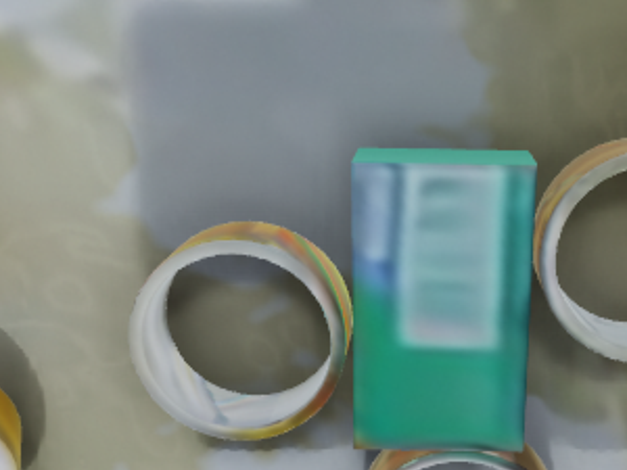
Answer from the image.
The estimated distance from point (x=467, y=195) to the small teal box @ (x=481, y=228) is 0.6 centimetres.
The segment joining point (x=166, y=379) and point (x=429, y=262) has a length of 5.1 centimetres.
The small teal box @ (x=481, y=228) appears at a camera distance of 11.8 centimetres.
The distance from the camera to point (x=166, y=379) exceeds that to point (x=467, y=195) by 2.2 centimetres.
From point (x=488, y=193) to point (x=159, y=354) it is 6.4 centimetres.
